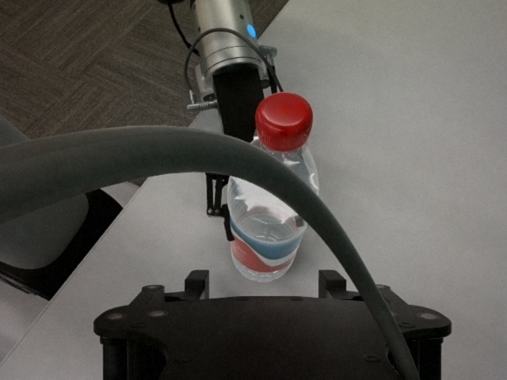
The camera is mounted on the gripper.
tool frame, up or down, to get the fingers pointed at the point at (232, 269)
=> You'd move down.
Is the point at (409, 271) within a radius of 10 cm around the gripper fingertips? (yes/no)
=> no
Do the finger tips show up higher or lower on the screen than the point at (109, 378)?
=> The finger tips are higher in the frame.
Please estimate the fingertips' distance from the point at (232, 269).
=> approx 24.7 cm
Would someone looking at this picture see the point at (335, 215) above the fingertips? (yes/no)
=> Yes.
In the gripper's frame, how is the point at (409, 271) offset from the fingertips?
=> Shift 15.9 cm to the right, 4.5 cm down and 24.5 cm forward.
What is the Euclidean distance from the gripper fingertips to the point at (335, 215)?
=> The gap is 28.9 cm.
